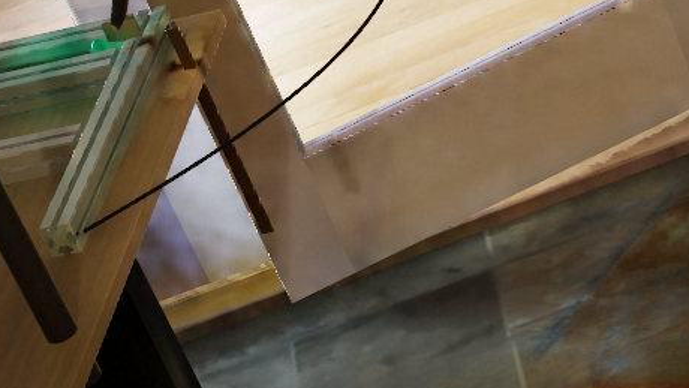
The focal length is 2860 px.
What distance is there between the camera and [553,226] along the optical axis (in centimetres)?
407.8

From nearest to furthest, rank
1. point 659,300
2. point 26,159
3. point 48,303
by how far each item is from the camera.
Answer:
point 48,303, point 26,159, point 659,300

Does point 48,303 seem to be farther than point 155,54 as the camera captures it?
No

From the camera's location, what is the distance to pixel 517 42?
399.4 centimetres

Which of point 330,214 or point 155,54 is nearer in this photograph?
point 155,54

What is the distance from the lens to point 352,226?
4.04m

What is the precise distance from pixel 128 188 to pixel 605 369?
92.7 centimetres

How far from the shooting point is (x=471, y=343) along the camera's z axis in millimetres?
3925

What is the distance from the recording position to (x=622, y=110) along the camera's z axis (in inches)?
160.27

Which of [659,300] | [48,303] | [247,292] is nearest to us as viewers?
[48,303]

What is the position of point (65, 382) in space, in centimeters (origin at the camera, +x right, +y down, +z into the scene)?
(-27.5, 18.6, 281.5)

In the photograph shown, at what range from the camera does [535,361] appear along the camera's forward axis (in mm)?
3838

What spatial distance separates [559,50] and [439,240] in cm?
34.2

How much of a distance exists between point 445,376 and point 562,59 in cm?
48.4

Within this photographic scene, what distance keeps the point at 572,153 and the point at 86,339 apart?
1365 mm

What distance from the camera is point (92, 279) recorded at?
9.697 ft

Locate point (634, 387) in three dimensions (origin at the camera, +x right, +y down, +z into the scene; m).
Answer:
(0.376, 0.251, 3.715)

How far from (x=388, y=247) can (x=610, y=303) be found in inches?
14.23

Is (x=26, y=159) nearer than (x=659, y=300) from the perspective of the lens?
Yes

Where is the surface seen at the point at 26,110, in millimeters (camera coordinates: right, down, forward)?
(-368, -97, 3308)

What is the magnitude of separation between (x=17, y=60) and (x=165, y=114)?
264 millimetres

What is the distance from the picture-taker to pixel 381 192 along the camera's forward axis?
13.221ft

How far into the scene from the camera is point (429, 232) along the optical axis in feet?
13.39
